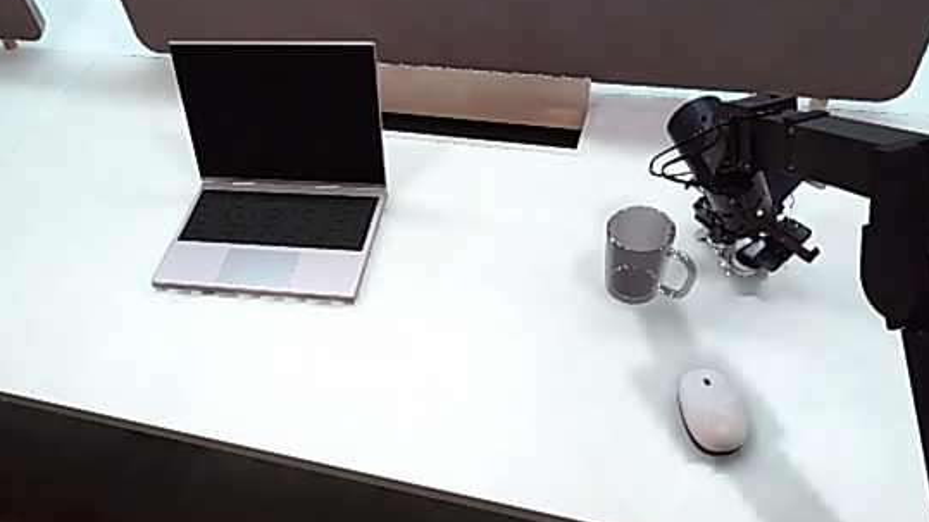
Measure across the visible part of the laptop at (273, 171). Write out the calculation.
True size ≈ 32.4 cm
Endpoints: (264, 296), (283, 43)
Size in the image = √((283 − 264)² + (296 − 43)²) = 254 px
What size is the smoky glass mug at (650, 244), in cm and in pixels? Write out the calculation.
True size ≈ 10.9 cm
Endpoints: (650, 207), (650, 301)
Size in the image = 301 − 207 = 94 px
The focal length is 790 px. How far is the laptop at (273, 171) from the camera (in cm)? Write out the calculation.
Distance from the camera = focal length × true size / size in the image = 790 × 32.4 / 254 = 100.8 cm
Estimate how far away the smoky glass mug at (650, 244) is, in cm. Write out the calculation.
Distance from the camera = focal length × true size / size in the image = 790 × 10.9 / 94 = 91.6 cm
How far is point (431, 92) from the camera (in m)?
1.231
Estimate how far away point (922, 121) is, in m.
1.069
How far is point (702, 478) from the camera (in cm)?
79.1
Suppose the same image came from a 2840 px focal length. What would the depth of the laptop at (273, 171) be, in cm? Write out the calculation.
Distance from the camera = focal length × true size / size in the image = 2840 × 32.4 / 254 = 362.3 cm
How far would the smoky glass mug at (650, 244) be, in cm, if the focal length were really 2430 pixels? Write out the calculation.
Distance from the camera = focal length × true size / size in the image = 2430 × 10.9 / 94 = 281.8 cm
